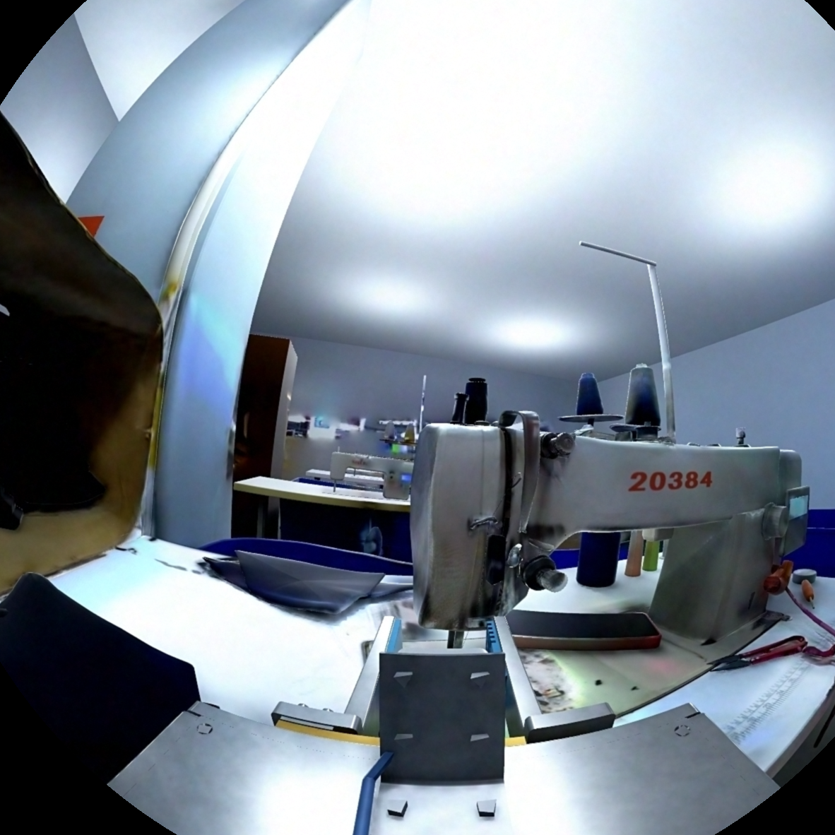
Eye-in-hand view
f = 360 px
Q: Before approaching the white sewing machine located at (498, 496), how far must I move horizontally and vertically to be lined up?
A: 34 mm right and 61 mm up in the gripper's own frame.
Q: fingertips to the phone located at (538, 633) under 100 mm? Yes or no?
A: no
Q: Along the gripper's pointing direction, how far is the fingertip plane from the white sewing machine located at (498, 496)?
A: That'd be 65 mm.
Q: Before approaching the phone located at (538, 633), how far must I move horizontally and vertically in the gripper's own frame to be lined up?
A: Aligning the claw with the phone located at (538, 633) in the gripper's own frame takes 96 mm right and 110 mm down.
